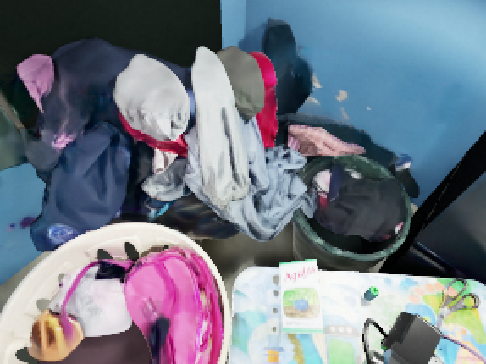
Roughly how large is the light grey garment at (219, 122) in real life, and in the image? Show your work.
Real size ~ 40.4 cm
Edge pixels: (214, 54), (227, 208)
Size in pixels = sqrt((227 - 214)**2 + (208 - 54)**2) = 155 px
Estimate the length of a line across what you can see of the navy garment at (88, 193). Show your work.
Real size ~ 17.8 cm
Edge pixels: (49, 174), (119, 209)
Size in pixels = sqrt((119 - 49)**2 + (209 - 174)**2) = 78 px
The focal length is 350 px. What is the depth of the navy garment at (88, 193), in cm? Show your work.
Depth = focal length * real size / size in pixels = 350 * 17.8 / 78 = 79.9 cm
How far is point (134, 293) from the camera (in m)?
0.80
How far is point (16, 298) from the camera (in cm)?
70.6
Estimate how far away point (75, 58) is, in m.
0.91
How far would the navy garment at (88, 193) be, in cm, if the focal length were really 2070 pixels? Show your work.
Depth = focal length * real size / size in pixels = 2070 * 17.8 / 78 = 472.4 cm
